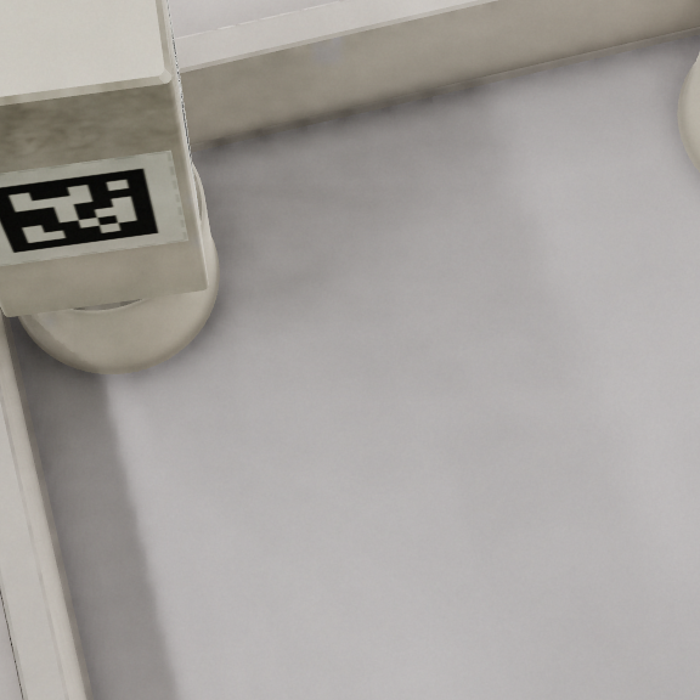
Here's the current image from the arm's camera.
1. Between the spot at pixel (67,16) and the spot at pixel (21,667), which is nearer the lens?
spot at pixel (67,16)
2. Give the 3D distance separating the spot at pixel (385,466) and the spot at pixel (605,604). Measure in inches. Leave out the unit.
1.6
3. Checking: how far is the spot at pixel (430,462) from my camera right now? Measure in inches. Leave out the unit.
10.8
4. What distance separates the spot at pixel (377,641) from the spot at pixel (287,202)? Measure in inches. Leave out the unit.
2.9
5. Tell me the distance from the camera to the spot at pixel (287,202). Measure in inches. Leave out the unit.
11.4
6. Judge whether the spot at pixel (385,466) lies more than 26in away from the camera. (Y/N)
N.
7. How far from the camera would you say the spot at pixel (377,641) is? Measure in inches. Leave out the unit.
10.4
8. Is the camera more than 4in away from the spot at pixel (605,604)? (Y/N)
Y.
